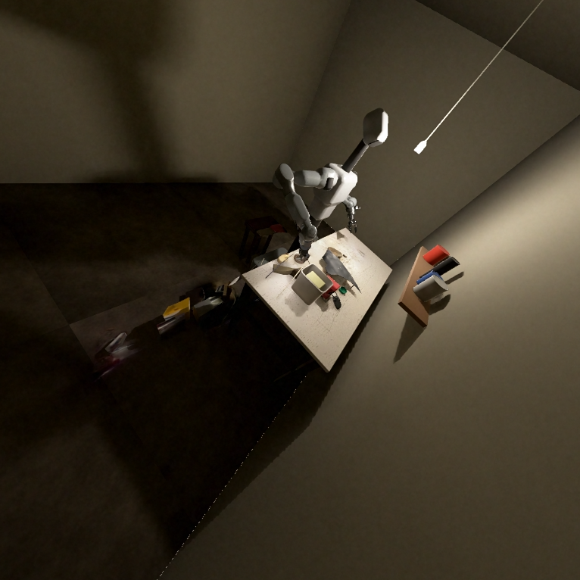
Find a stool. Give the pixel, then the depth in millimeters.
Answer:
[261,226], 1923 millimeters

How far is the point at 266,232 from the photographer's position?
1897 mm

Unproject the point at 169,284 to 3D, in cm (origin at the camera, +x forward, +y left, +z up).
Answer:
(167.0, 115.7, 6.9)

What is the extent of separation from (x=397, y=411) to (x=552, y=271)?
658mm

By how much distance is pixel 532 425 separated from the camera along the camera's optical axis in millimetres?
323

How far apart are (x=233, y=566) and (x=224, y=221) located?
281.7cm

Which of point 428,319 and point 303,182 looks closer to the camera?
point 428,319

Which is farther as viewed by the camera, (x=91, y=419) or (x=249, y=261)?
(x=249, y=261)

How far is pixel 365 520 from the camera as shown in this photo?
404 mm

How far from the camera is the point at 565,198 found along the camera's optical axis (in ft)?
2.641

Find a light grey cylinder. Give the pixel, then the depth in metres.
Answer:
(422,292), 0.941 metres

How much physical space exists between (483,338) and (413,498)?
19.09 inches

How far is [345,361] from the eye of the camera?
4.108 feet

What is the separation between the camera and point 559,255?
0.578 m

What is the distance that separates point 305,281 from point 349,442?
758 millimetres

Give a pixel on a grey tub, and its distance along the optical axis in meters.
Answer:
(306, 285), 1.089 meters

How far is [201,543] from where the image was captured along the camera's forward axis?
81.5 cm

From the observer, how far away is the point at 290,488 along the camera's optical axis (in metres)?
0.664

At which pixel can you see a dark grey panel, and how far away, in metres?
(332, 263), 1.446 metres

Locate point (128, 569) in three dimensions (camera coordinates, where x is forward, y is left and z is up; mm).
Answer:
(837, 765, -1315)

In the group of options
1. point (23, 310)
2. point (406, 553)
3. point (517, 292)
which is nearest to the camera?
point (406, 553)
